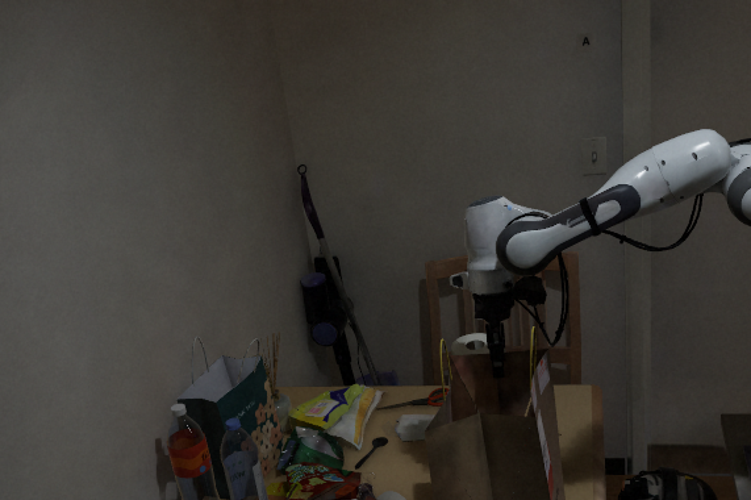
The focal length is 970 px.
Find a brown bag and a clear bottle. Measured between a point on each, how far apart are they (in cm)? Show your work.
Brown bag: at (476, 458), depth ≈ 173.5 cm
Clear bottle: at (186, 448), depth ≈ 201.5 cm
Offset in the image plane ≈ 56.3 cm
Depth offset = 201.5 − 173.5 = 28.0 cm
Straight-line distance = √(offset in the image plane² + depth offset²) = √(56.3² + 28.0²) = 62.9 cm
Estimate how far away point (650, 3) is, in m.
2.665
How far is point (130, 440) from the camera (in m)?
1.974
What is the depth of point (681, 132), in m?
2.799
